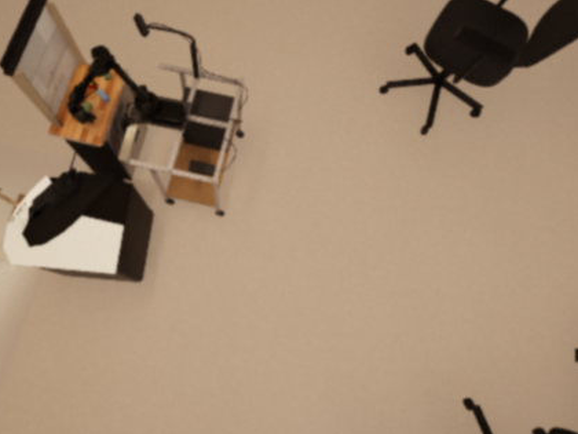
Question: How distant is pixel (425,134) from the black jacket at (58,211)?
Answer: Approx. 2.13 m.

Question: Judge whether the black jacket at (58,211) lies more than 2.4 m away from the camera.
Answer: No.

Question: Is pixel (24,222) or pixel (501,51) the nearer one?
Answer: Pixel (24,222).

Question: Give the depth of pixel (120,126) relative to the camera.
Answer: Approx. 1.69 m.

